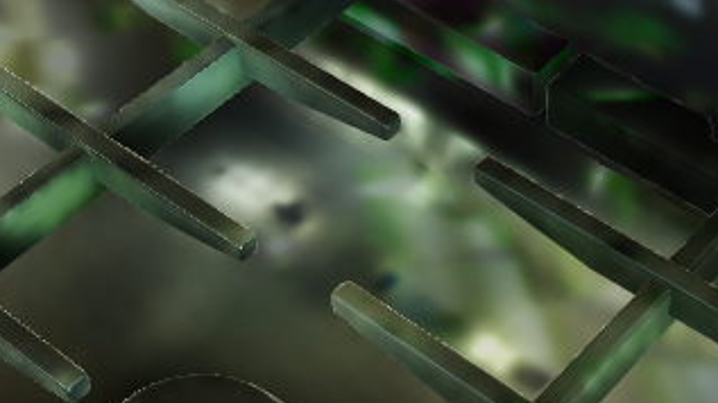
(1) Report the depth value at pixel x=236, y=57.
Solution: Approximately 49.2 cm
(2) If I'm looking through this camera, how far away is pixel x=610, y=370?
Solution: Approximately 40.6 cm
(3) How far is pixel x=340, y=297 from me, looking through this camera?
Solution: Approximately 41.5 cm
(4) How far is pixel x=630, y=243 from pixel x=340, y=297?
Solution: Approximately 7.6 cm
